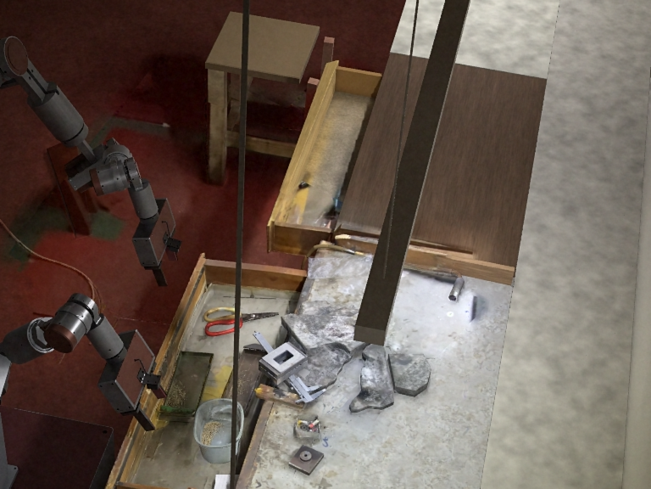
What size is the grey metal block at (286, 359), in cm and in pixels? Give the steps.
Real size: about 9.9 cm
Edges: (264, 374), (300, 350)
Size in the image = sqrt((300 - 264)^2 + (374 - 350)^2) = 43 px
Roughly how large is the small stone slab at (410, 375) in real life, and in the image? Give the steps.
Real size: about 8.9 cm
Edges: (390, 374), (429, 376)
Size in the image = sqrt((429 - 390)^2 + (376 - 374)^2) = 39 px
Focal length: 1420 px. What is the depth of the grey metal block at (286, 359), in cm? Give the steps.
Distance from the camera = focal length * real size / size in the image = 1420 * 9.9 / 43 = 326.9 cm
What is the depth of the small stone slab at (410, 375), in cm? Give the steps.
Distance from the camera = focal length * real size / size in the image = 1420 * 8.9 / 39 = 324.1 cm
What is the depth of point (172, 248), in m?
3.363
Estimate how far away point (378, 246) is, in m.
2.420
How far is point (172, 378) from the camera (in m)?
3.398
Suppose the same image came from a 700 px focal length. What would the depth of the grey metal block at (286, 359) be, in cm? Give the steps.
Distance from the camera = focal length * real size / size in the image = 700 * 9.9 / 43 = 161.2 cm
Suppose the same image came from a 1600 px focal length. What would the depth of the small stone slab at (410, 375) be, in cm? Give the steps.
Distance from the camera = focal length * real size / size in the image = 1600 * 8.9 / 39 = 365.1 cm
